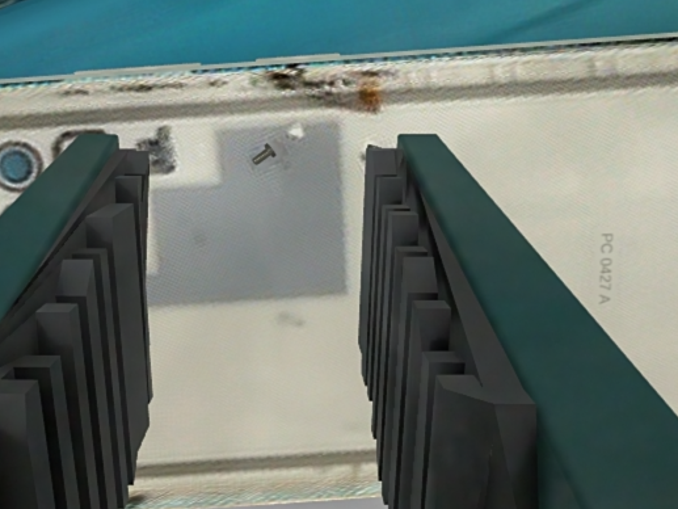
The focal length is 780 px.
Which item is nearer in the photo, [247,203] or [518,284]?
[518,284]

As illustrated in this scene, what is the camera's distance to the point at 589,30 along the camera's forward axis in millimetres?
137

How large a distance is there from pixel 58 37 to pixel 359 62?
53mm

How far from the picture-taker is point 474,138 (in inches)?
5.38

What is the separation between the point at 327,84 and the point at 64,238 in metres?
0.084

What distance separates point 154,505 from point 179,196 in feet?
0.182

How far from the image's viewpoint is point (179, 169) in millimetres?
133

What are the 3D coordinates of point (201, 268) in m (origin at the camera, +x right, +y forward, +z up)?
(-0.025, 0.138, -0.002)

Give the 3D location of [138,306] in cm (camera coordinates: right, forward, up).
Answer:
(-1.8, 6.8, -0.4)

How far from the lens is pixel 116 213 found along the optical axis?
0.193 feet

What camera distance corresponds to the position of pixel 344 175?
13.6cm

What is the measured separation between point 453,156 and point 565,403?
3.7 centimetres

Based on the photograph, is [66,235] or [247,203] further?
[247,203]

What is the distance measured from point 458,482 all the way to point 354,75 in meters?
0.100

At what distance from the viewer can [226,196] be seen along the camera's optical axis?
0.443ft

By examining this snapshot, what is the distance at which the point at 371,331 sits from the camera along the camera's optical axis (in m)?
0.074

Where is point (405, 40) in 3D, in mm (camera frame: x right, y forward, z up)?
(12, 134, 38)

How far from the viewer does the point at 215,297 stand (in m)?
0.139

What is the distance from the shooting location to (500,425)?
0.127 ft

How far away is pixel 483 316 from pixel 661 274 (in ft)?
0.361
